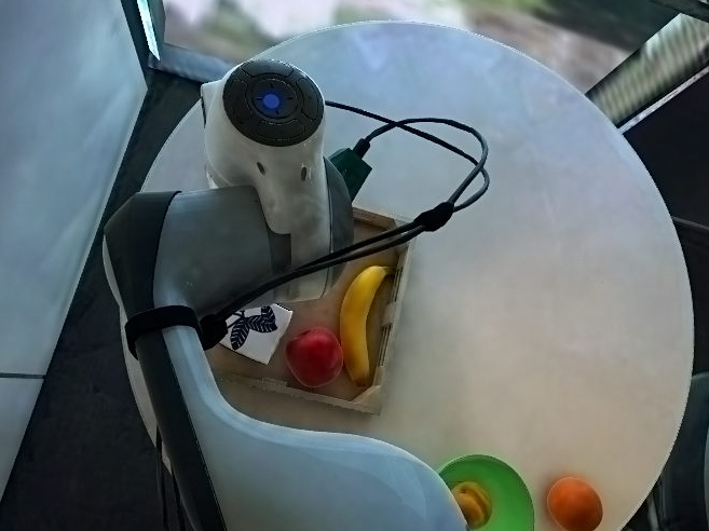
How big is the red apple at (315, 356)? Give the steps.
Physical size ≈ 7.7 cm
Edge pixels: (303, 332), (328, 382)
Size in the image = √((328 − 303)² + (382 − 332)²) = 56 px
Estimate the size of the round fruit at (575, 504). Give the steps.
Physical size ≈ 7.0 cm
Edge pixels: (557, 523), (593, 487)
Size in the image = √((593 − 557)² + (523 − 487)²) = 51 px
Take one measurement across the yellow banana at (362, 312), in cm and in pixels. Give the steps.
Physical size ≈ 15.2 cm
Edge pixels: (348, 371), (374, 266)
Size in the image = √((374 − 348)² + (371 − 266)²) = 108 px
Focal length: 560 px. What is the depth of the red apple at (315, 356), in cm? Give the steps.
Depth = focal length × physical size ÷ size in the image = 560 × 7.7 ÷ 56 = 77.0 cm
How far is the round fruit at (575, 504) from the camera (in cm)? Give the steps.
Depth = focal length × physical size ÷ size in the image = 560 × 7.0 ÷ 51 = 76.9 cm
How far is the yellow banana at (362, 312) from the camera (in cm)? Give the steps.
Depth = focal length × physical size ÷ size in the image = 560 × 15.2 ÷ 108 = 78.8 cm
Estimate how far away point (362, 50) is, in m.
0.943
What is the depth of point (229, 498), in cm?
28.6
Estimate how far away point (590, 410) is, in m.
0.875
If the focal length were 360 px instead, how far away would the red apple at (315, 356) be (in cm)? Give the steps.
Depth = focal length × physical size ÷ size in the image = 360 × 7.7 ÷ 56 = 49.5 cm
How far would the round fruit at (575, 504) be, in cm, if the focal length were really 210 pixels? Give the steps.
Depth = focal length × physical size ÷ size in the image = 210 × 7.0 ÷ 51 = 28.8 cm
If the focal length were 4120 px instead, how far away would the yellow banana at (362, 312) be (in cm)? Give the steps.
Depth = focal length × physical size ÷ size in the image = 4120 × 15.2 ÷ 108 = 579.9 cm
